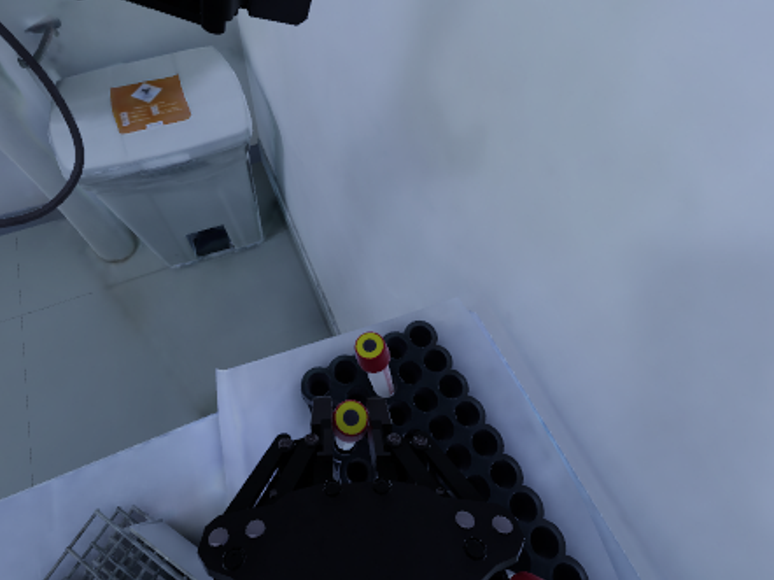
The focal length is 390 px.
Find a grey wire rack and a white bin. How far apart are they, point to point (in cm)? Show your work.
Grey wire rack: pixel (175, 552), depth ≈ 19.0 cm
White bin: pixel (167, 141), depth ≈ 76.7 cm
Offset across the image ≈ 49.8 cm
Depth offset = 76.7 - 19.0 = 57.7 cm
Total distance = sqrt(offset across the image^2 + depth offset^2) = sqrt(49.8^2 + 57.7^2) = 76.2 cm
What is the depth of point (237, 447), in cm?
23.3
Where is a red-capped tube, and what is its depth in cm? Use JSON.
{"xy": [372, 361], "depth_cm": 18.3}
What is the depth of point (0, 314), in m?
1.111
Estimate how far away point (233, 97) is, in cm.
82.0
